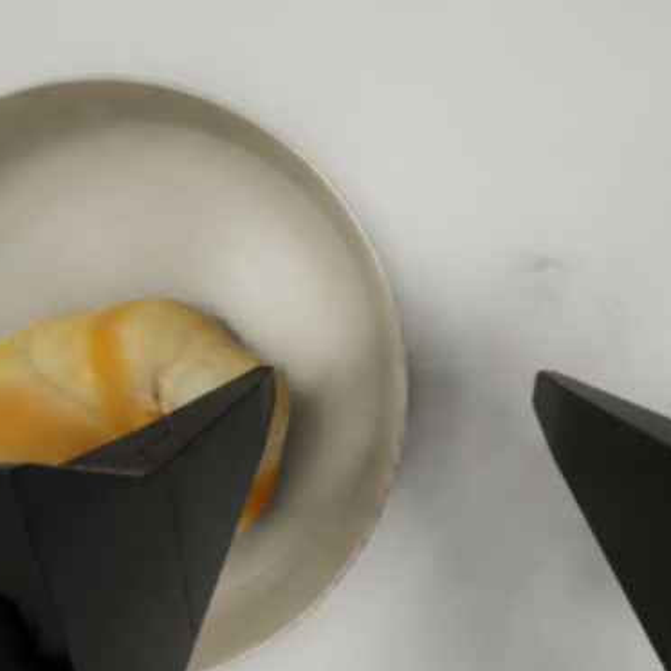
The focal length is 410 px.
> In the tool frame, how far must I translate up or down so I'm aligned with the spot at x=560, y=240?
up: 1.1 in
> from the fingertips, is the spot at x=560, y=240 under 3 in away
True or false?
false
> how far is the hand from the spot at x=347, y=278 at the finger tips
2.4 in
